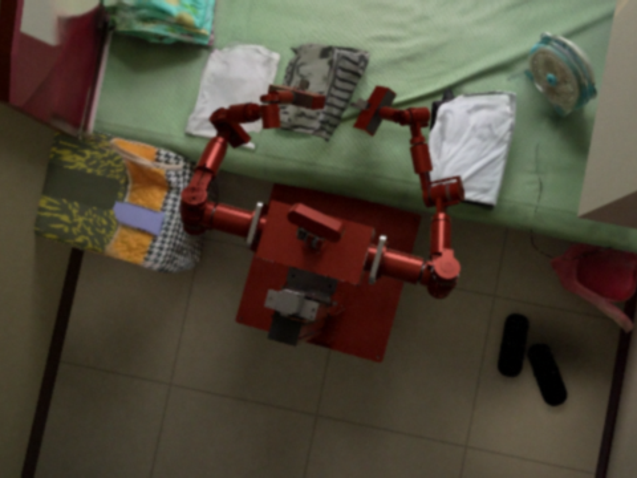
- Based on this photo, what's the distance between point (128, 221) and the patchwork cloth near (109, 190)?
A. 13 cm
B. 8 cm
- A.
- How far away from the viewer does point (303, 260) sit?
A. 657 cm
B. 389 cm
C. 230 cm
- C.
- how far away is the patchwork cloth near (109, 190) from the camera in this shot
A. 287 cm
B. 178 cm
- A.
- What's the distance from my viewpoint to point (186, 35)?
A. 771 cm
B. 281 cm
C. 170 cm
D. 466 cm
- B.
- What's the z-distance of the black slipper near (543, 368) from the camera?
A. 143 cm
B. 66 cm
C. 309 cm
- C.
- From the camera, how far is point (424, 181)?
A. 255 cm
B. 129 cm
- A.
